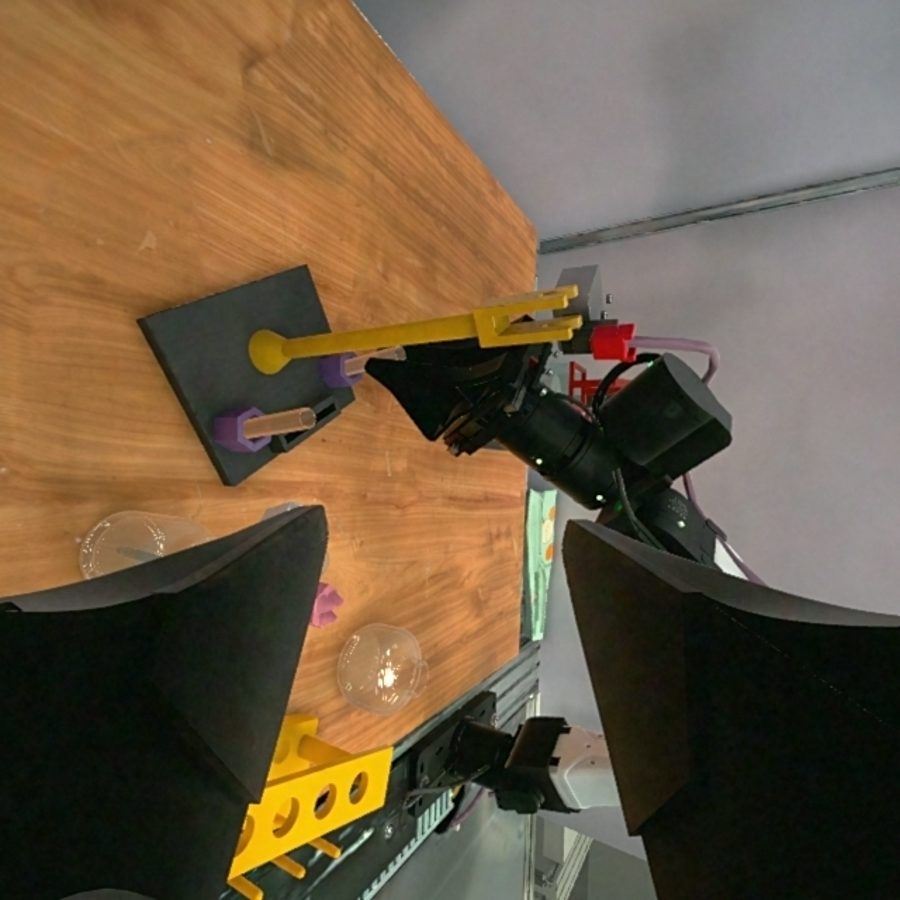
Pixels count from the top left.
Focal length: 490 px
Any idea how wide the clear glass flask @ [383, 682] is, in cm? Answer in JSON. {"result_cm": 7.7}
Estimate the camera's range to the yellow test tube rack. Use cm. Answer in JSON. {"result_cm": 38.5}
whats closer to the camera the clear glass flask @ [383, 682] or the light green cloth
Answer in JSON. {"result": "clear glass flask"}
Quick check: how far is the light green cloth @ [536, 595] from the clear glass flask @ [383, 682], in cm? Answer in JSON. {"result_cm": 49.1}
